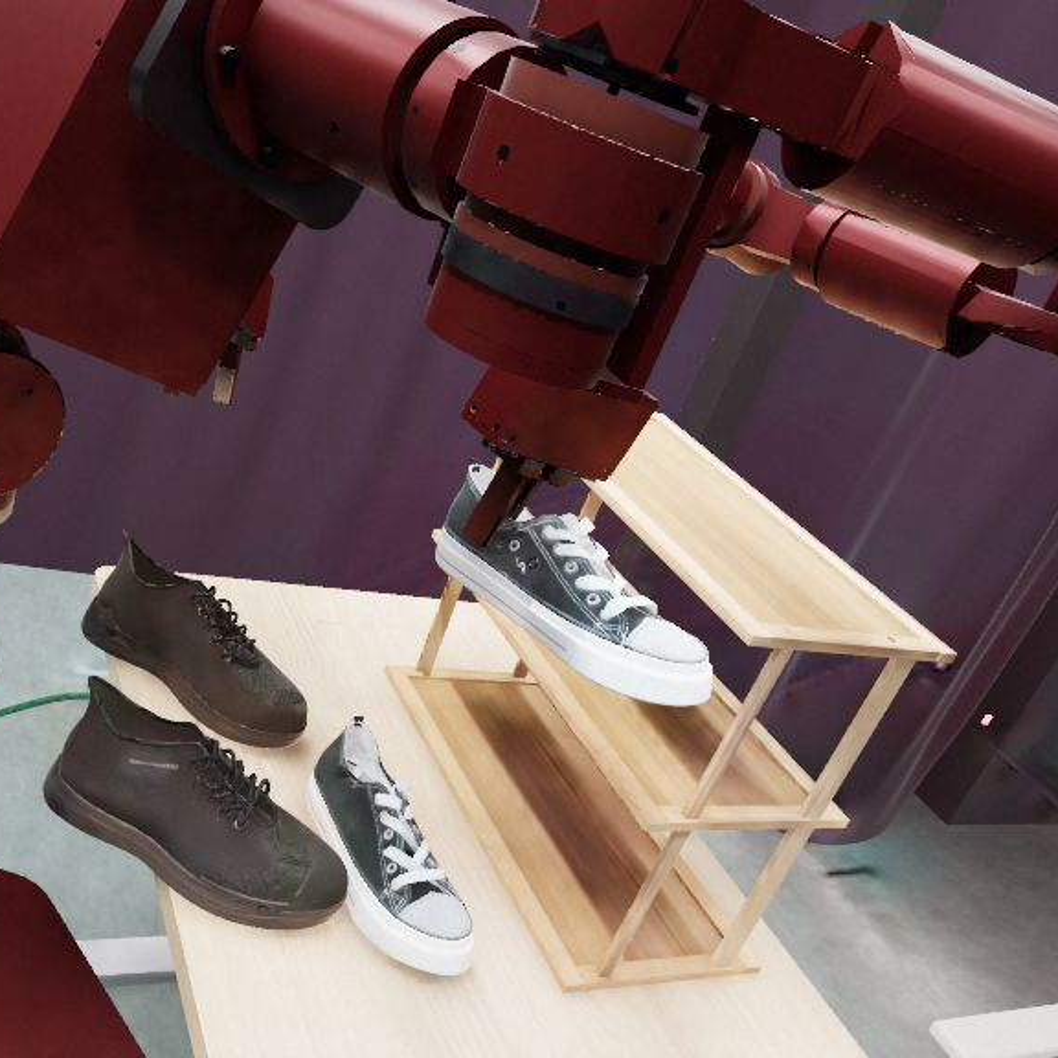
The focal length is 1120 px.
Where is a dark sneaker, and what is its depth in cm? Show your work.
Location: (250, 875)
Edges: (69, 733), (339, 908)
Size in the image = √((339 - 69)² + (908 - 733)²) = 322 px
Actual size ≈ 26.7 cm
Depth = focal length × actual size / size in the image = 1120 × 26.7 / 322 = 92.9 cm
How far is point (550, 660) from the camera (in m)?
1.075
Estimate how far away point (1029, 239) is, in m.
0.510
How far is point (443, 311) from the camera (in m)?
0.478
